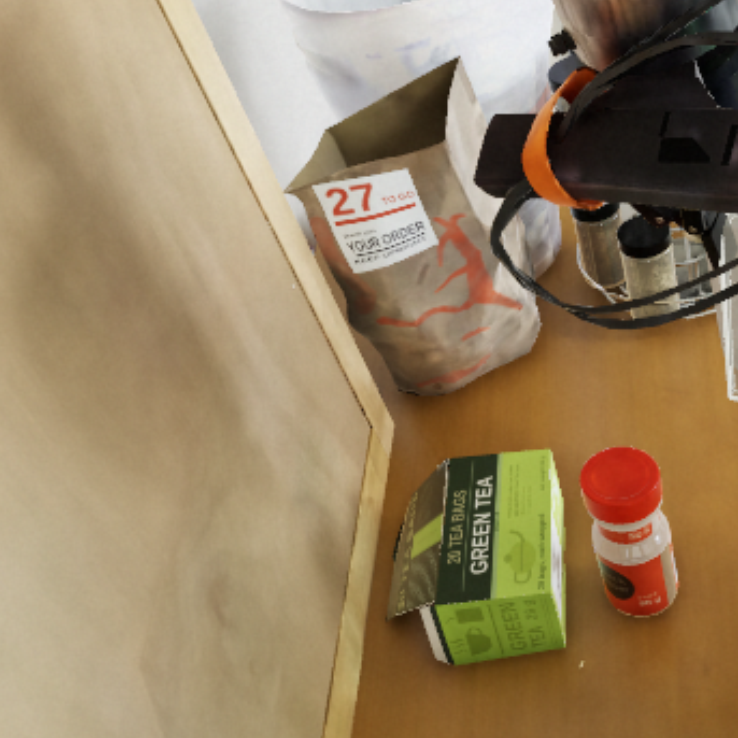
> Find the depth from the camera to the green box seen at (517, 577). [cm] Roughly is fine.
77
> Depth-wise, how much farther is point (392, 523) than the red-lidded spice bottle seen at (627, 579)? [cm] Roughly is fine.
16
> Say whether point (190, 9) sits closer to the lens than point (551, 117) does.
no
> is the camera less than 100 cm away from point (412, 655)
yes
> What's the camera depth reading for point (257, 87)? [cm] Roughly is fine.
122
